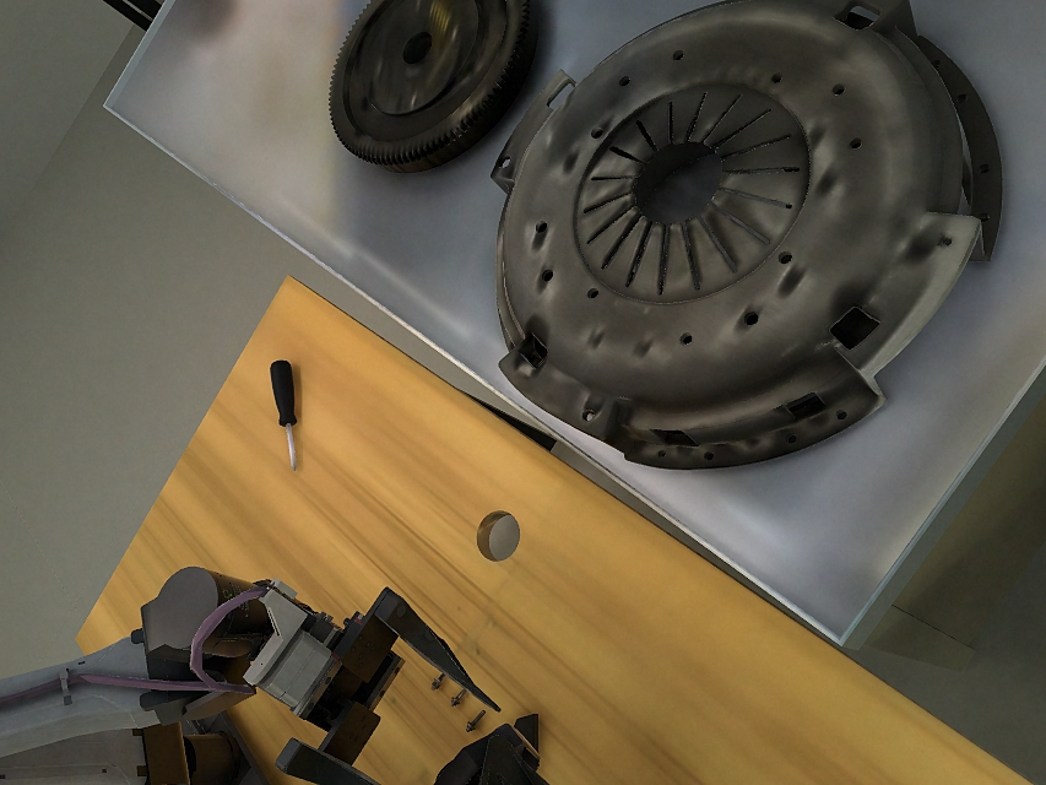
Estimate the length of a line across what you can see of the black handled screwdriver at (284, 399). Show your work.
Physical size: about 15.0 cm
Opposite edges: (279, 359), (293, 470)
Size in pixels = sqrt((293 - 279)^2 + (470 - 359)^2) = 112 px
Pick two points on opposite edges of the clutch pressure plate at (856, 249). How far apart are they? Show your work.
Physical size: about 40.1 cm
Opposite edges: (496, 243), (1000, 224)
Size in pixels = sqrt((1000 - 496)^2 + (243 - 224)^2) = 504 px
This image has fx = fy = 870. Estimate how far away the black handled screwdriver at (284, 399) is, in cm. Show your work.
Depth = focal length * physical size / size in pixels = 870 * 15.0 / 112 = 116.5 cm
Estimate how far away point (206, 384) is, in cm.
242.6
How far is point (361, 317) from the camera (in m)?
2.16
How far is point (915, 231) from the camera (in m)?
0.61
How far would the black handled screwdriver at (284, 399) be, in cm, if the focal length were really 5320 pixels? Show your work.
Depth = focal length * physical size / size in pixels = 5320 * 15.0 / 112 = 712.5 cm
